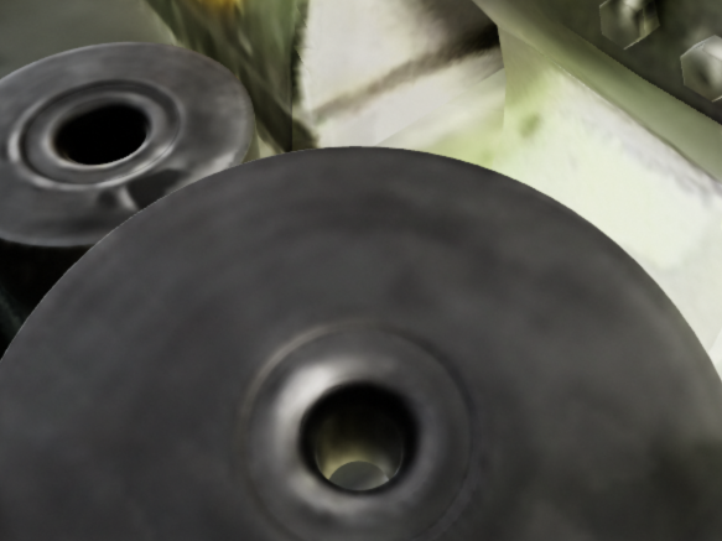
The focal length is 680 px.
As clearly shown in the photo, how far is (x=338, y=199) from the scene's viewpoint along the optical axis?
10.7cm

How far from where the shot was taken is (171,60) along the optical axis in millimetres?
237

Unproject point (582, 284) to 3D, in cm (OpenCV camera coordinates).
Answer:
(3.2, 0.2, 9.9)

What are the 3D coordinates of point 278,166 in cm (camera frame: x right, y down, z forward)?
(-1.4, -1.8, 11.1)

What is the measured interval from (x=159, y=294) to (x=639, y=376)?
6.7 centimetres

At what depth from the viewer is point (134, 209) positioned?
194mm

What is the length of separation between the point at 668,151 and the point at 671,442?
0.08m

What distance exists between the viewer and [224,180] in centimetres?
10.9

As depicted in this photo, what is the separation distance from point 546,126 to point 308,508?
0.15 meters

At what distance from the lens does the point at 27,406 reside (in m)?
0.09

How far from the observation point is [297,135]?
23.9cm

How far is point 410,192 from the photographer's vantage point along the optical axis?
0.11m

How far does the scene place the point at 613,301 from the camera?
9.7cm

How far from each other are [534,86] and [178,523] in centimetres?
15.7

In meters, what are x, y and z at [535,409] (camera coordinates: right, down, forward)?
(0.023, 0.017, 0.089)

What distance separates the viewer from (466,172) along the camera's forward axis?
110 mm
